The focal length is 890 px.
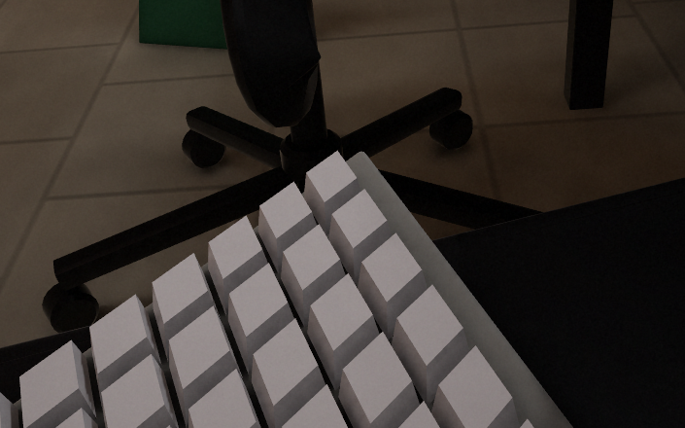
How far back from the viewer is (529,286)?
0.25 meters

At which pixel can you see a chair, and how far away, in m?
(275,32), 0.528 m

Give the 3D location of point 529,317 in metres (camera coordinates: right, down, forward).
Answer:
(0.049, 0.027, 0.236)

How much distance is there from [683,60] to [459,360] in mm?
1353

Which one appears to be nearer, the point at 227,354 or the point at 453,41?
the point at 227,354

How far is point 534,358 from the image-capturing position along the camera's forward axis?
22.3 centimetres

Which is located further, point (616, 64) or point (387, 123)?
point (616, 64)

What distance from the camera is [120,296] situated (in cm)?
105.9

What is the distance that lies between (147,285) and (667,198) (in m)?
0.87

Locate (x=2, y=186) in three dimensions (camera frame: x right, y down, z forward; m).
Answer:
(-0.493, -0.040, 1.288)

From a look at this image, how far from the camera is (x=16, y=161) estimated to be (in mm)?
1342

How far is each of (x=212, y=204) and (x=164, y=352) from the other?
78.0cm

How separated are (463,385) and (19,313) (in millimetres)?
961

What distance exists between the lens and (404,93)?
4.622ft

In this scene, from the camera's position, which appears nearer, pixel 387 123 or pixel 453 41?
pixel 387 123

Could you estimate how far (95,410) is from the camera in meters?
0.20

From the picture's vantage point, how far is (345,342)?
0.20m

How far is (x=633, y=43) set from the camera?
4.862 feet
